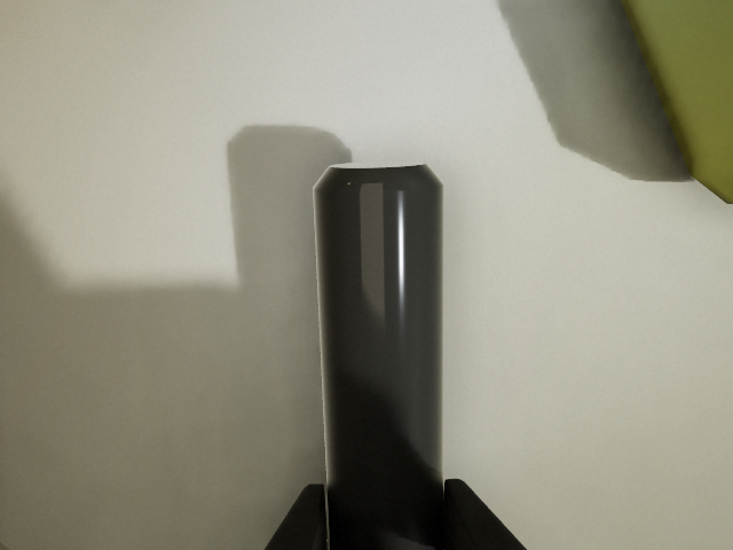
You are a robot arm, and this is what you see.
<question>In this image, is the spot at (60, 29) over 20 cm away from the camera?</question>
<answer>No.</answer>
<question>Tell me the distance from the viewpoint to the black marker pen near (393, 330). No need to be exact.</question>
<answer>9 cm.</answer>
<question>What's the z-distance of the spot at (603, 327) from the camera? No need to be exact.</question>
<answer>12 cm.</answer>
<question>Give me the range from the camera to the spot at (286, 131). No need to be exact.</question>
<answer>11 cm.</answer>
